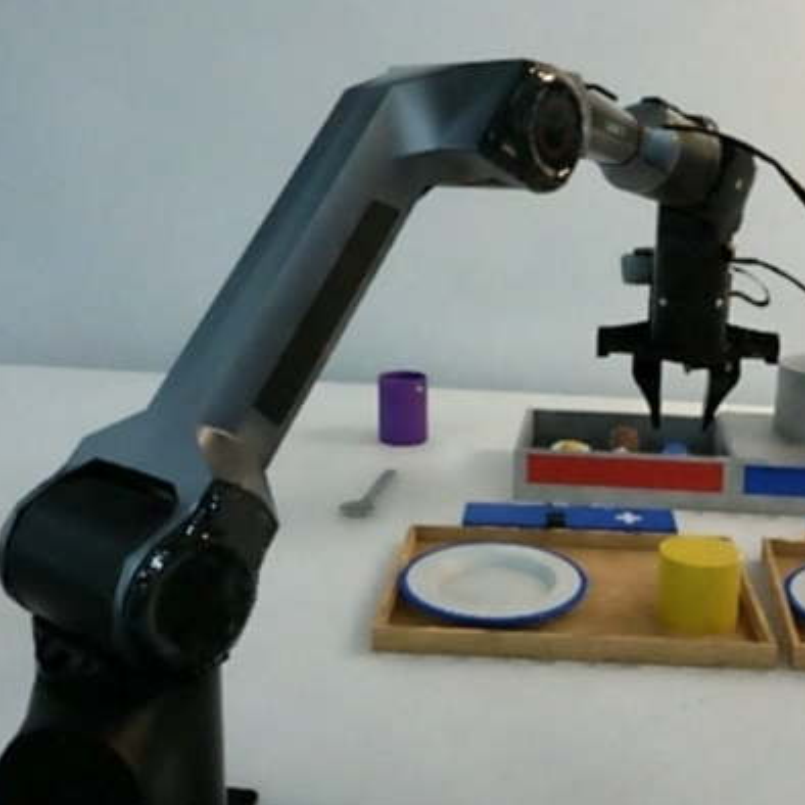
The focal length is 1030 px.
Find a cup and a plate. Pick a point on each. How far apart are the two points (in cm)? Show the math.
Cup: at (691, 581), depth ≈ 62.5 cm
Plate: at (442, 589), depth ≈ 68.6 cm
Offset in the image plane ≈ 15.3 cm
Depth offset = 68.6 - 62.5 = 6.1 cm
Straight-line distance = √(offset in the image plane² + depth offset²) = √(15.3² + 6.1²) = 16.5 cm
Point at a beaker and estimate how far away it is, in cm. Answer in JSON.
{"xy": [399, 417], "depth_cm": 100.5}
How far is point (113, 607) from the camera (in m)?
0.365
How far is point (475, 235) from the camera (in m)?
1.193
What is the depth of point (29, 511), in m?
0.414
